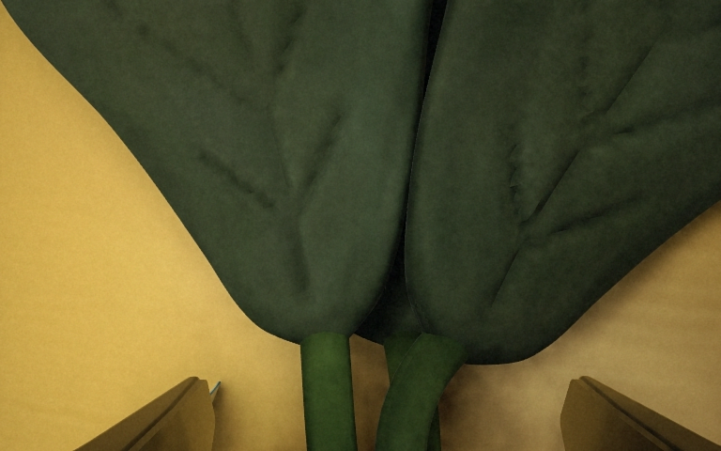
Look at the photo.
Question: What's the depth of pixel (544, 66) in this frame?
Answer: 10.7 cm.

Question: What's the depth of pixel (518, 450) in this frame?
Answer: 15.3 cm.

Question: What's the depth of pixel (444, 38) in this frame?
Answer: 10.6 cm.

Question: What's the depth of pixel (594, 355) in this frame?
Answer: 14.5 cm.

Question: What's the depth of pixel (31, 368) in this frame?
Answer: 17.4 cm.

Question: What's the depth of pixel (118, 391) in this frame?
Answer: 17.1 cm.

